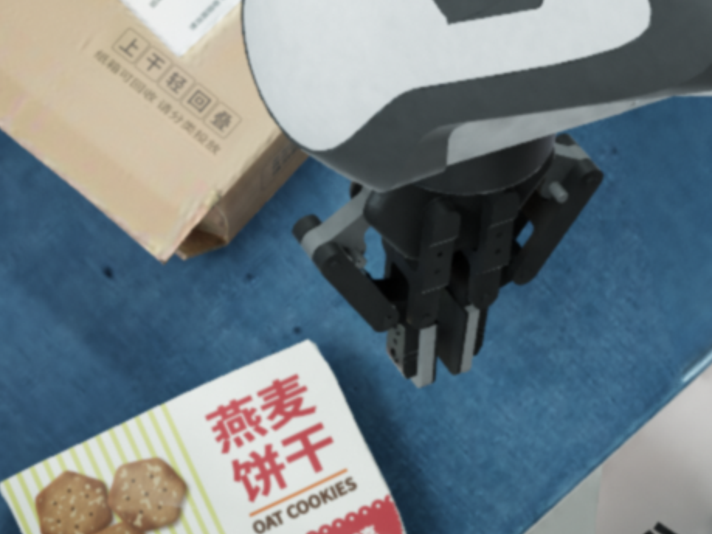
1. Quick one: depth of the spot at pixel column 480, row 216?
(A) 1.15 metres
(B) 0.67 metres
A
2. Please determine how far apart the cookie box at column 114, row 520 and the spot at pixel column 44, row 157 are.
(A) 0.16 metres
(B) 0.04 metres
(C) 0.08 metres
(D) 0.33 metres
A
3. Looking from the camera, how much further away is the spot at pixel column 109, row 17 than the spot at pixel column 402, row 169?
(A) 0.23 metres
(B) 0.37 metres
B
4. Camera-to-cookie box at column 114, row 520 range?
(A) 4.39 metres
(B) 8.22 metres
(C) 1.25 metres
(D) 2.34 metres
C
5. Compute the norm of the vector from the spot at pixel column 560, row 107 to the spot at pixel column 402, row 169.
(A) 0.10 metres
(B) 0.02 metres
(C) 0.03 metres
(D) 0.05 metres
A
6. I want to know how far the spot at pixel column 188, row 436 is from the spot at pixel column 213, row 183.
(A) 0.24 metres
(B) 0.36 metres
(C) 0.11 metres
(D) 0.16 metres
C
